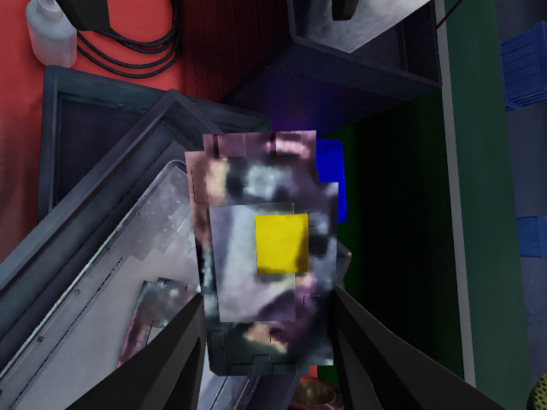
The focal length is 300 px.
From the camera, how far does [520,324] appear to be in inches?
39.14

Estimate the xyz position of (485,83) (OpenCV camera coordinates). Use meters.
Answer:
(0.712, -0.409, 1.010)

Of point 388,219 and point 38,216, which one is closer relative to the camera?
point 38,216

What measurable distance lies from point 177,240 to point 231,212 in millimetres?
142

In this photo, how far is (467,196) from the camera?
34.19 inches

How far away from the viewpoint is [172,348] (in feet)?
0.241

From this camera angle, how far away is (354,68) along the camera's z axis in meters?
0.276

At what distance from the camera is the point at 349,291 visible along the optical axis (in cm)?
57.3

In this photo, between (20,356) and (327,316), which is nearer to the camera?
(327,316)

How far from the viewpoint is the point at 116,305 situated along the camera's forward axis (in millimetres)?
197

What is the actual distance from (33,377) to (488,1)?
1.538m

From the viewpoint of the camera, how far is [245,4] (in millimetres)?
273

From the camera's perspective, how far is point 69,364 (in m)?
0.181

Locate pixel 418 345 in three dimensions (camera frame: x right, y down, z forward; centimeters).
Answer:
(32.6, 31.7, 67.8)

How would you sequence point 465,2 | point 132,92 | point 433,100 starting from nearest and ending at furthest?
point 132,92
point 433,100
point 465,2

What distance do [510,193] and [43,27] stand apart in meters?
1.293

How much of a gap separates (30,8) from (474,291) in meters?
1.055
